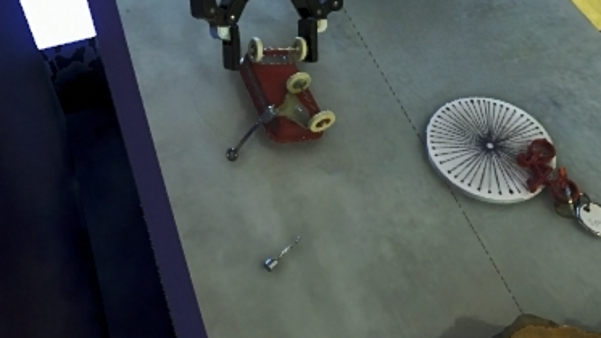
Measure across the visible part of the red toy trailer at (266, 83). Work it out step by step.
True size ≈ 9.2 cm
Opposite edges: (255, 38), (282, 143)
Size in pixels = √((282 − 255)² + (143 − 38)²) = 108 px
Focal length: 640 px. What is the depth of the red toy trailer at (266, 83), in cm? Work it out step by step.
Distance = focal length × true size / size in pixels = 640 × 9.2 / 108 = 54.5 cm
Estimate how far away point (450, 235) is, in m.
0.49
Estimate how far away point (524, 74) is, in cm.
58.5
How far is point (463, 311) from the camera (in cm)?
45.2
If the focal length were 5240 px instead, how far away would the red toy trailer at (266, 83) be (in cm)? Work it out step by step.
Distance = focal length × true size / size in pixels = 5240 × 9.2 / 108 = 446.4 cm
